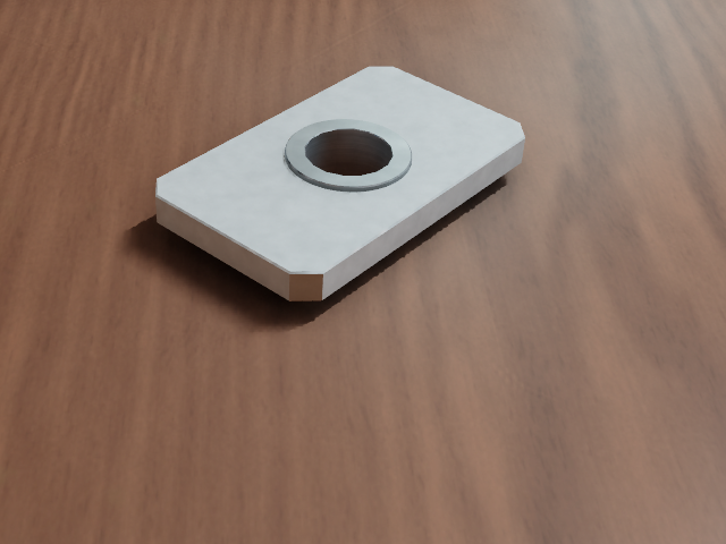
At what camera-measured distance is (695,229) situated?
0.985 feet

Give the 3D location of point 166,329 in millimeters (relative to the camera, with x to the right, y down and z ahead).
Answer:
(-42, 12, 260)

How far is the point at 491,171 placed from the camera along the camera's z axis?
0.299 meters

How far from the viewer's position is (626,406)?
0.817 ft

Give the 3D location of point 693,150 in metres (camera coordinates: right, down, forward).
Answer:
(0.089, -0.033, 0.330)

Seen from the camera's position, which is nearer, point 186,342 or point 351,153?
point 186,342

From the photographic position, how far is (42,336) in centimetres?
25.6

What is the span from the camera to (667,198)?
310 millimetres

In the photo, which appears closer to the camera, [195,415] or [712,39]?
[195,415]

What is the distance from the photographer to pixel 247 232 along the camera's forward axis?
0.875 ft

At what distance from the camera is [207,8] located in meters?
0.381

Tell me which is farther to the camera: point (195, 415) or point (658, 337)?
point (658, 337)

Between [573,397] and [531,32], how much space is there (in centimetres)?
16.4

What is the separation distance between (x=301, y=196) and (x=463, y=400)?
6.3cm

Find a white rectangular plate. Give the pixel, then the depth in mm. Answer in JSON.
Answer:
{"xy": [312, 181], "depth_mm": 282}

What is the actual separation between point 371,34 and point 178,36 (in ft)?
0.190

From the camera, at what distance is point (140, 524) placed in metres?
0.218

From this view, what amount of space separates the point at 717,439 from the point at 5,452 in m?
0.138
